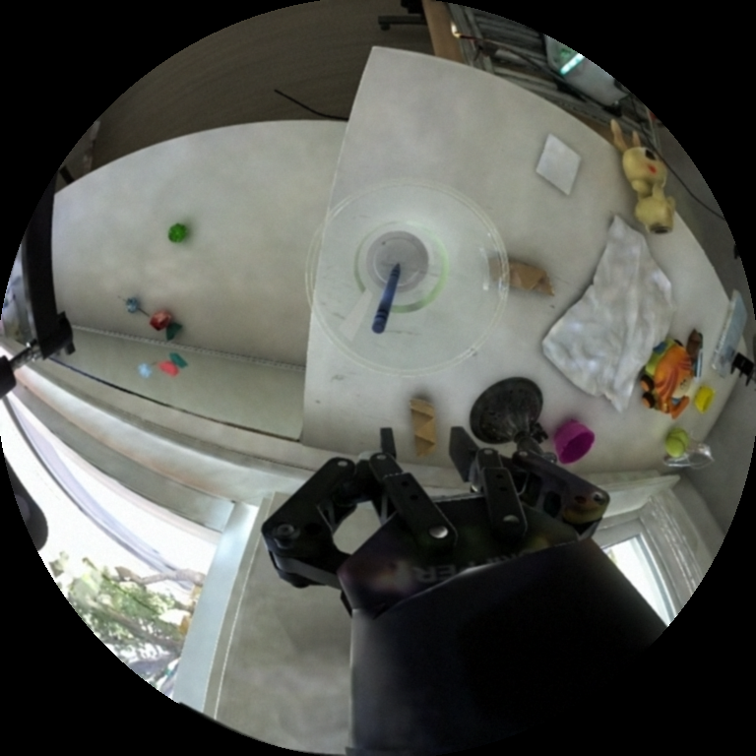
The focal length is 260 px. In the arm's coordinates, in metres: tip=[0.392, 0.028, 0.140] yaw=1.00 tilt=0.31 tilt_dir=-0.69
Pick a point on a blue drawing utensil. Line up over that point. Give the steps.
Blue drawing utensil: pixel (390, 288)
Where the gripper would land: (409, 370)
Offset right in the image ≈ -0.023 m
Offset up in the image ≈ 0.087 m
Image right, in the arm's axes = (cos(yaw), sin(yaw)) = (cos(1.00), sin(1.00)) = (0.540, 0.841)
Image up, in the arm's axes = (-sin(yaw), cos(yaw)) = (-0.841, 0.540)
Move = offset right × image right + offset up × image up = -0.023 × (0.540, 0.841) + 0.087 × (-0.841, 0.540) = (-0.086, 0.028) m
Target = tip + move = (0.392, 0.028) + (-0.086, 0.028) = (0.306, 0.056) m
Distance to move = √((-0.086)² + 0.028²) = 0.090 m
Lined up already (within 0.02 m)? 0.090 ≥ 0.02, so no
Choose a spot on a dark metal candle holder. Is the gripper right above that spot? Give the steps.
Dark metal candle holder: pixel (513, 419)
Where the gripper would land: (409, 370)
Offset right in the image ≈ 0.113 m
Offset up in the image ≈ -0.038 m
Image right, in the arm's axes = (cos(yaw), sin(yaw)) = (cos(1.00), sin(1.00)) = (0.540, 0.841)
Image up, in the arm's axes = (-sin(yaw), cos(yaw)) = (-0.841, 0.540)
Move = offset right × image right + offset up × image up = 0.113 × (0.540, 0.841) + (-0.038) × (-0.841, 0.540) = (0.093, 0.075) m
Target = tip + move = (0.392, 0.028) + (0.093, 0.075) = (0.485, 0.103) m
Distance to move = √(0.093² + 0.075²) = 0.119 m
Lined up (within 0.02 m)? 0.119 ≥ 0.02, so no
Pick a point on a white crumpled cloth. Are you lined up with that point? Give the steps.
White crumpled cloth: pixel (617, 298)
Where the gripper would land: (409, 370)
Offset right in the image ≈ 0.234 m
Offset up in the image ≈ 0.102 m
Image right, in the arm's axes = (cos(yaw), sin(yaw)) = (cos(1.00), sin(1.00)) = (0.540, 0.841)
Image up, in the arm's axes = (-sin(yaw), cos(yaw)) = (-0.841, 0.540)
Move = offset right × image right + offset up × image up = 0.234 × (0.540, 0.841) + 0.102 × (-0.841, 0.540) = (0.041, 0.252) m
Target = tip + move = (0.392, 0.028) + (0.041, 0.252) = (0.433, 0.280) m
Distance to move = √(0.041² + 0.252²) = 0.255 m
Lined up (within 0.02 m)? 0.255 ≥ 0.02, so no
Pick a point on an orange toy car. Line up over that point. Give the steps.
Orange toy car: pixel (669, 366)
Where the gripper would land: (409, 370)
Offset right in the image ≈ 0.356 m
Offset up in the image ≈ 0.044 m
Image right, in the arm's axes = (cos(yaw), sin(yaw)) = (cos(1.00), sin(1.00)) = (0.540, 0.841)
Image up, in the arm's axes = (-sin(yaw), cos(yaw)) = (-0.841, 0.540)
Move = offset right × image right + offset up × image up = 0.356 × (0.540, 0.841) + 0.044 × (-0.841, 0.540) = (0.155, 0.323) m
Target = tip + move = (0.392, 0.028) + (0.155, 0.323) = (0.547, 0.351) m
Distance to move = √(0.155² + 0.323²) = 0.358 m
Lined up already (within 0.02 m)? 0.358 ≥ 0.02, so no
